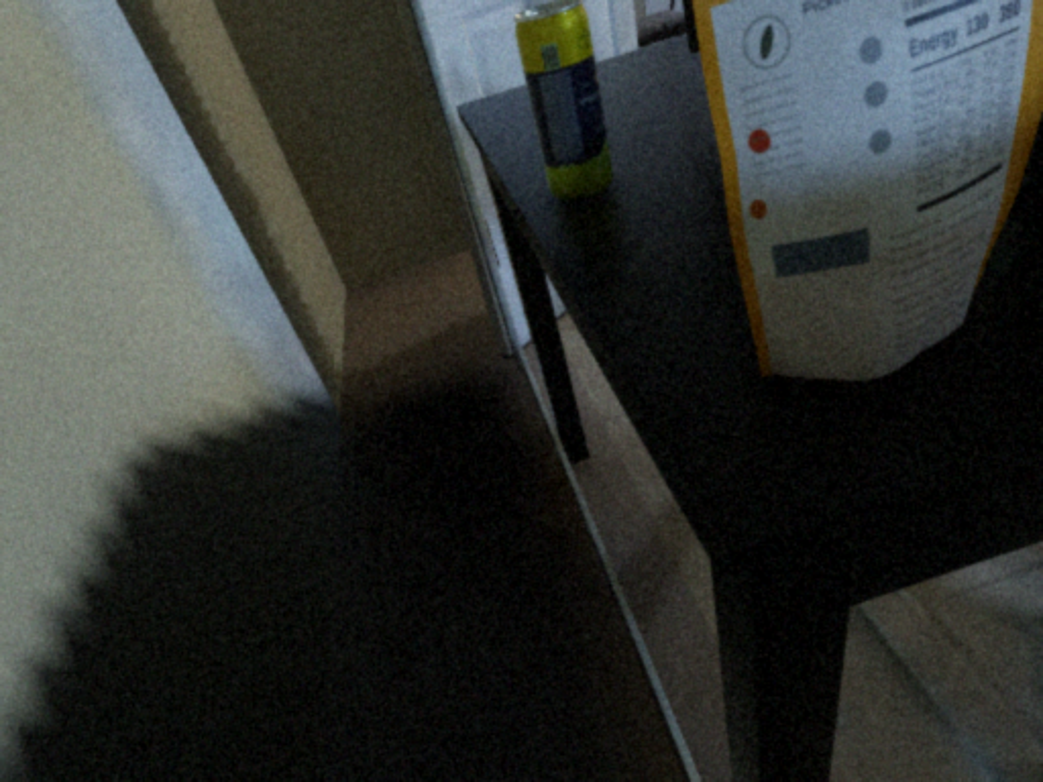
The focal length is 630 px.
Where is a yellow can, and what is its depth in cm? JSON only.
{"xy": [542, 53], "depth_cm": 47.9}
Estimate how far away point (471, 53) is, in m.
1.37
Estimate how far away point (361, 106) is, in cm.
203.4
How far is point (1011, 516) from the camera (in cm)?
29.5
